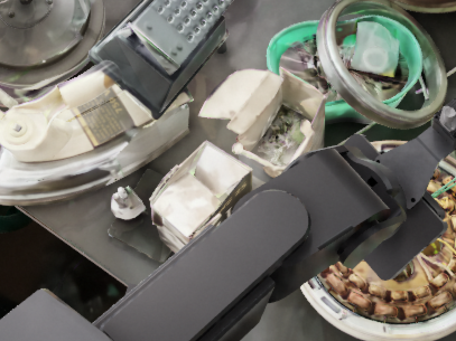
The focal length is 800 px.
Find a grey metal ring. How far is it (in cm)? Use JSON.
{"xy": [437, 91], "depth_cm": 84.6}
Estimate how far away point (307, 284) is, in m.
0.75
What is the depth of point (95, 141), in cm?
83.4
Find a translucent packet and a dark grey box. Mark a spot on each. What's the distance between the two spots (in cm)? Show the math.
Translucent packet: at (384, 46), depth ≈ 82.9 cm
Dark grey box: at (165, 57), depth ≈ 76.5 cm
Gap in the image plane ≈ 22.4 cm
Depth gap = 82.9 − 76.5 = 6.4 cm
Straight-line distance = √(gap in the image plane² + depth gap²) = √(22.4² + 6.4²) = 23.3 cm
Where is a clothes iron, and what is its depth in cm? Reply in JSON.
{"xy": [94, 144], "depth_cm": 83.4}
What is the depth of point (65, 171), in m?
0.84
